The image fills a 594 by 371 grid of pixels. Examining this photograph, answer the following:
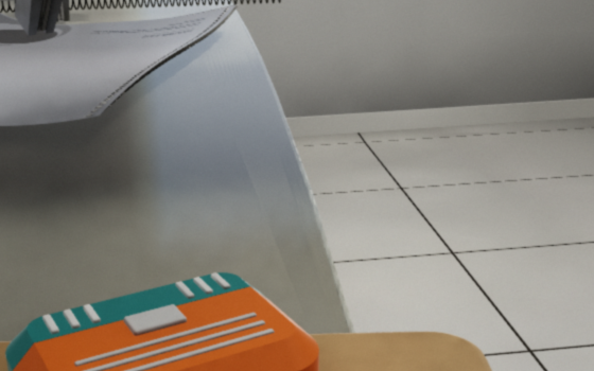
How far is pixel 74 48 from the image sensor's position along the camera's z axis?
2.002 ft

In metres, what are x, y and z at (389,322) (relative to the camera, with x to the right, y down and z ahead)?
(0.189, 0.280, 1.746)

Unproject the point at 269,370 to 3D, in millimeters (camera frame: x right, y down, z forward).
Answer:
(-5, 37, 170)

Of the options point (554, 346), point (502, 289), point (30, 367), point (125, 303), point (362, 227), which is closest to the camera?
point (30, 367)

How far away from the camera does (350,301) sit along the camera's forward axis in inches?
72.12

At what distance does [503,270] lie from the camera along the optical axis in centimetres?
196.5

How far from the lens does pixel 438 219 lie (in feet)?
7.377

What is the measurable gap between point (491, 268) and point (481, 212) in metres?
0.342

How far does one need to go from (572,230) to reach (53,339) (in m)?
2.135

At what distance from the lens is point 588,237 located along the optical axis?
2.132 m

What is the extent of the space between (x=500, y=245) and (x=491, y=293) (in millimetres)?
258

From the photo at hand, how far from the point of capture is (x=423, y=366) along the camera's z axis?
20.3 cm

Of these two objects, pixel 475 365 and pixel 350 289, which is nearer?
pixel 475 365

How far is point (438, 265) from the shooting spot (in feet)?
6.540

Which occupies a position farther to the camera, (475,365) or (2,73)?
(2,73)

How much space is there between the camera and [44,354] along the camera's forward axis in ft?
0.555

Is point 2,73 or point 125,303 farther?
point 2,73

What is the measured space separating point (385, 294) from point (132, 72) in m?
1.429

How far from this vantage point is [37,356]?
0.556 ft

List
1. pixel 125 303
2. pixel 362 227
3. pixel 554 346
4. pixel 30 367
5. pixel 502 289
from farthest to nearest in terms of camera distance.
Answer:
pixel 362 227 → pixel 502 289 → pixel 554 346 → pixel 125 303 → pixel 30 367

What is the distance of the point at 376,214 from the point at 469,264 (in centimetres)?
36.1

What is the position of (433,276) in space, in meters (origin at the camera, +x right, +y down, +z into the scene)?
(0.308, 0.205, 1.942)

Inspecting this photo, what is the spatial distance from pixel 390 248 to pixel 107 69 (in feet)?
5.266
